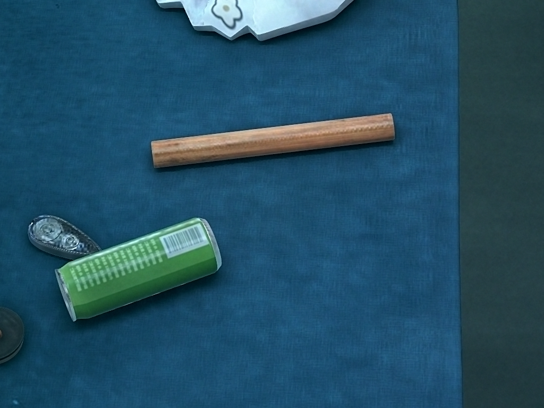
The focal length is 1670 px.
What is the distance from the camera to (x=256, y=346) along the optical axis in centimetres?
153.1

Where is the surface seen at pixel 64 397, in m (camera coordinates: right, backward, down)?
(-0.187, -1.507, 0.174)

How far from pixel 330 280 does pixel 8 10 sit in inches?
19.25

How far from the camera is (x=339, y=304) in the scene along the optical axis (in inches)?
61.23

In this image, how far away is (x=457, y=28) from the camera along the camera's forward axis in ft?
5.751

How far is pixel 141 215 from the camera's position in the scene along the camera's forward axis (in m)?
1.624

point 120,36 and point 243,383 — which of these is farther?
point 120,36

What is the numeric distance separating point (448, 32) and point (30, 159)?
45.3cm

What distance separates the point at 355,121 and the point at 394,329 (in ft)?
0.748

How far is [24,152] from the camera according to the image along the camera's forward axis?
5.496 ft

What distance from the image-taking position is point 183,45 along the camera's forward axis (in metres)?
1.752

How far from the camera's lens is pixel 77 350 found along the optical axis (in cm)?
153.6

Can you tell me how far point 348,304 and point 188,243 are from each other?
0.521ft

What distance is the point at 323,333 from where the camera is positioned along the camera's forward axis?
5.043 ft

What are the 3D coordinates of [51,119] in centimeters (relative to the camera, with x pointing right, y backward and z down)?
(-22.4, -169.9, -8.5)

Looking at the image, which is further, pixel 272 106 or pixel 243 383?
pixel 272 106

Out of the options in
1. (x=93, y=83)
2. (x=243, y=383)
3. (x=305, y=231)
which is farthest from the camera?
(x=93, y=83)
